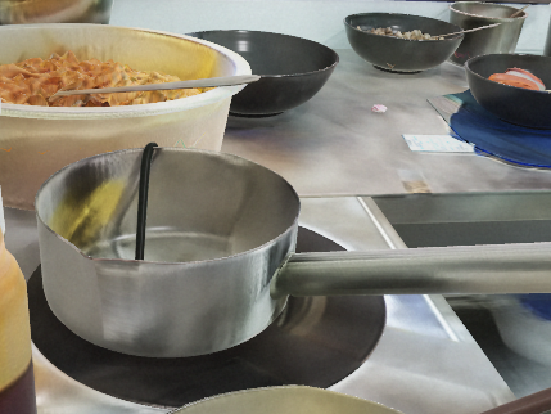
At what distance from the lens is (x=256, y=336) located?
569 millimetres

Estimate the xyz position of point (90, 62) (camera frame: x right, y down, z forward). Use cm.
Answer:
(-22.4, -17.4, 92.1)

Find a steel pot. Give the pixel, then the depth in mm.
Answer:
(208,255), 665 mm

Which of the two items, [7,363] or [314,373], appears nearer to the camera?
[7,363]

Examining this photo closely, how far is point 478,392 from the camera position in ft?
1.743

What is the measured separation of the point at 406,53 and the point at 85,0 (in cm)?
49.2

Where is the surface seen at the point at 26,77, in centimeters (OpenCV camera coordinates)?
(-28.4, -14.7, 86.6)

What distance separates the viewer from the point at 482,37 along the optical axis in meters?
1.282

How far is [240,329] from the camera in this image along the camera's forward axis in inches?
21.04

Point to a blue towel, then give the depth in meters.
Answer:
(497, 138), 0.998 meters

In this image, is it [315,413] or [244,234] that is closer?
[315,413]

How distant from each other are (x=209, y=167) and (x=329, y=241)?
5.30 inches

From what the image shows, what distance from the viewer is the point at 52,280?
535 mm

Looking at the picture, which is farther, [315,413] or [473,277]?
[473,277]

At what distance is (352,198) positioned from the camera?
2.633 ft

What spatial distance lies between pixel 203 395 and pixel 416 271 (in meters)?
0.163

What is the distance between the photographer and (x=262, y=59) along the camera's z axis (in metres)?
1.127

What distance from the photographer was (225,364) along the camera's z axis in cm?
53.6

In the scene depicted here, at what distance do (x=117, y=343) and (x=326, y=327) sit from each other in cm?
16.3
